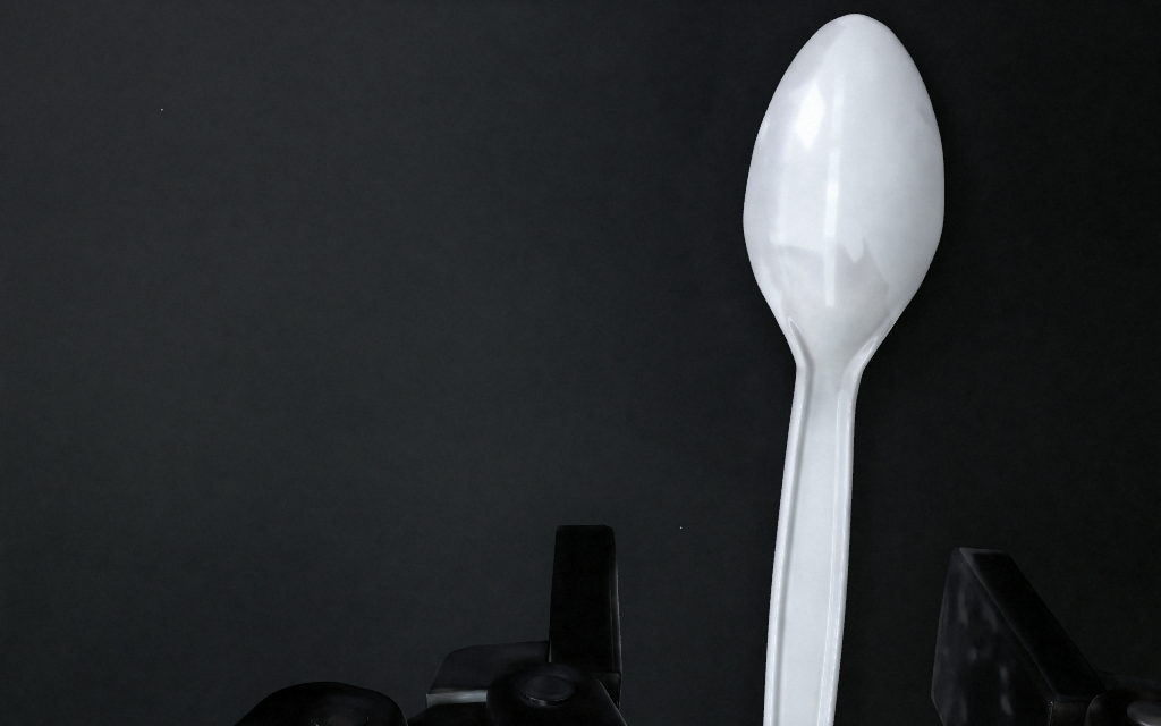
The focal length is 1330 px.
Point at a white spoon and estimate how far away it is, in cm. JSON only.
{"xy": [852, 89], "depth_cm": 19.8}
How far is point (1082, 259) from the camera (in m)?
0.213
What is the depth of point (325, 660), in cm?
23.7
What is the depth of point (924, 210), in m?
0.202
